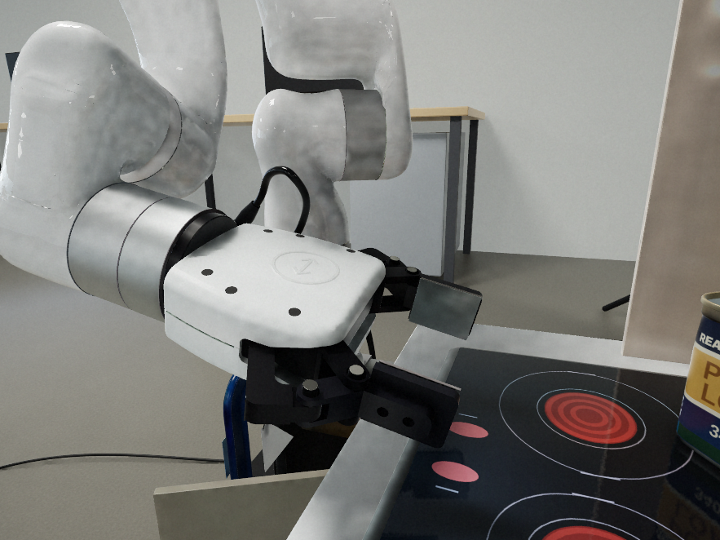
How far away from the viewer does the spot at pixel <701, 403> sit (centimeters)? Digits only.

25

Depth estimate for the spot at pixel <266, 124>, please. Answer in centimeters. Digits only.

46

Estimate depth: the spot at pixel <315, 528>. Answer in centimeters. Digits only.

21

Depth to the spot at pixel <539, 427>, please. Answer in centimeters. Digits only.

28

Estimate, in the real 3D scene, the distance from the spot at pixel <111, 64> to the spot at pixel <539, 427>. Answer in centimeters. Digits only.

32

